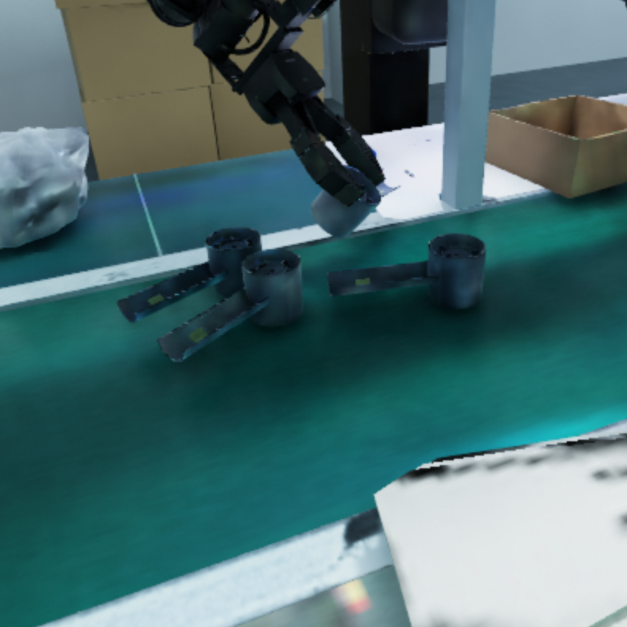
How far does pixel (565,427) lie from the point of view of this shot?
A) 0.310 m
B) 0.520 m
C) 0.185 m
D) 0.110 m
B) 0.520 m

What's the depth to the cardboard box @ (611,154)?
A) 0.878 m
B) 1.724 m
A) 0.878 m

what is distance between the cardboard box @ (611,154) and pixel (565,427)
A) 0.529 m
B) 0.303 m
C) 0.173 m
A) 0.529 m

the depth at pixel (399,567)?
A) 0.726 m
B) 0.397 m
B) 0.397 m

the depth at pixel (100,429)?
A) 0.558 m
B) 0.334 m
A) 0.558 m

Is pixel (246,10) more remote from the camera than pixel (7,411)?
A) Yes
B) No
A) Yes

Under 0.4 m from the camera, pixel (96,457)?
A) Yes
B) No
B) No

